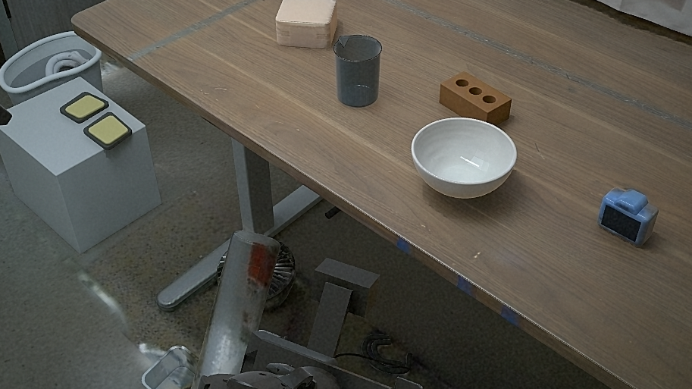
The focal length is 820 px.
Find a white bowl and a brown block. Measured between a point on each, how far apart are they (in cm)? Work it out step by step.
White bowl: at (467, 155), depth ≈ 118.5 cm
Brown block: at (468, 104), depth ≈ 125.7 cm
Gap across the image ≈ 8.0 cm
Depth gap = 125.7 - 118.5 = 7.2 cm
Total distance = sqrt(gap across the image^2 + depth gap^2) = sqrt(8.0^2 + 7.2^2) = 10.8 cm
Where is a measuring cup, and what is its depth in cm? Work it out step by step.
Location: (363, 70)
Edge pixels: (357, 34), (357, 107)
Span in the image = 107 - 34 = 73 px
True span ≈ 11.6 cm
Depth = focal length * true span / span in the image = 820 * 11.6 / 73 = 130.3 cm
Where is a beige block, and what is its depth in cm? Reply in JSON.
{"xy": [295, 22], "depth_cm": 142.6}
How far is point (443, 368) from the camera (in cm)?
194.6
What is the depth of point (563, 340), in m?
0.95
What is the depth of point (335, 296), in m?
0.57
